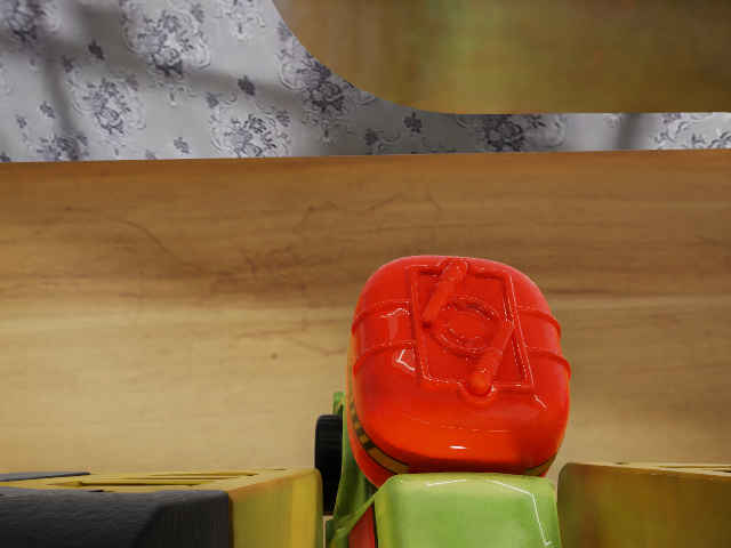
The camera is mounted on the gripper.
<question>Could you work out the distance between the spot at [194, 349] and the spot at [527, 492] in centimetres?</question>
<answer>9.6 cm</answer>
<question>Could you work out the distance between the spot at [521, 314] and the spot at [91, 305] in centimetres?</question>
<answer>10.9 cm</answer>
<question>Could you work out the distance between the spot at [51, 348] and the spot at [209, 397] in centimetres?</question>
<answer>3.5 cm</answer>
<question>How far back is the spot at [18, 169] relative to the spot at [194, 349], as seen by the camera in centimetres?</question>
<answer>3.9 cm</answer>
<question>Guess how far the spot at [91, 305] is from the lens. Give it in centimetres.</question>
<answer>18.2 cm</answer>
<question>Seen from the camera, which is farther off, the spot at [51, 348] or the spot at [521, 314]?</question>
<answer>the spot at [51, 348]</answer>
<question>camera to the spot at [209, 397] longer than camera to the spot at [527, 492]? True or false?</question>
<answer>true</answer>
